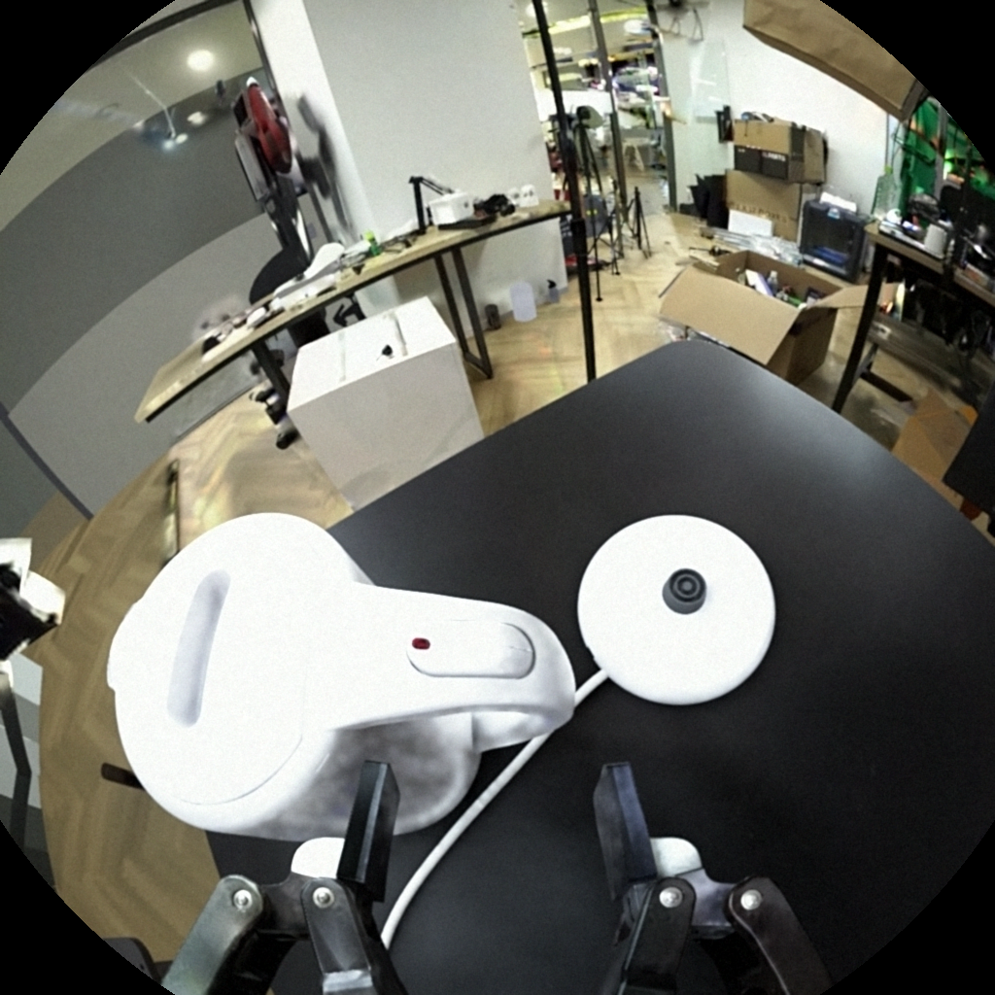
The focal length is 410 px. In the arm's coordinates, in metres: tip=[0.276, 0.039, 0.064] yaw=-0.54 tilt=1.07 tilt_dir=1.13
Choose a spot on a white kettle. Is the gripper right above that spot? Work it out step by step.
White kettle: at (398, 676)
Where the gripper would land: (540, 779)
Gap right in the picture ~ -0.021 m
Gap up in the picture ~ 0.024 m
Picture right, in the arm's axes = (cos(yaw), sin(yaw)) = (cos(-0.54), sin(-0.54)) = (0.858, -0.514)
Picture up, in the arm's axes = (-sin(yaw), cos(yaw)) = (0.514, 0.858)
Move = gap right * picture right + gap up * picture up = -0.021 * (0.858, -0.514) + 0.024 * (0.514, 0.858) = (-0.006, 0.031) m
Target = tip + move = (0.276, 0.039) + (-0.006, 0.031) = (0.270, 0.070) m
Length of the move = sqrt((-0.006)**2 + 0.031**2) = 0.032 m
Lined up (within 0.02 m)? 0.032 >= 0.02, so no
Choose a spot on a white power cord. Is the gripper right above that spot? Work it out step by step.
White power cord: at (453, 836)
Where the gripper would land: (540, 779)
Gap right in the picture ~ -0.050 m
Gap up in the picture ~ -0.036 m
Picture right, in the arm's axes = (cos(yaw), sin(yaw)) = (cos(-0.54), sin(-0.54)) = (0.858, -0.514)
Picture up, in the arm's axes = (-sin(yaw), cos(yaw)) = (0.514, 0.858)
Move = gap right * picture right + gap up * picture up = -0.050 * (0.858, -0.514) + (-0.036) * (0.514, 0.858) = (-0.061, -0.005) m
Target = tip + move = (0.276, 0.039) + (-0.061, -0.005) = (0.215, 0.034) m
Length of the move = sqrt((-0.061)**2 + (-0.005)**2) = 0.061 m
Lined up (within 0.02 m)? 0.061 >= 0.02, so no
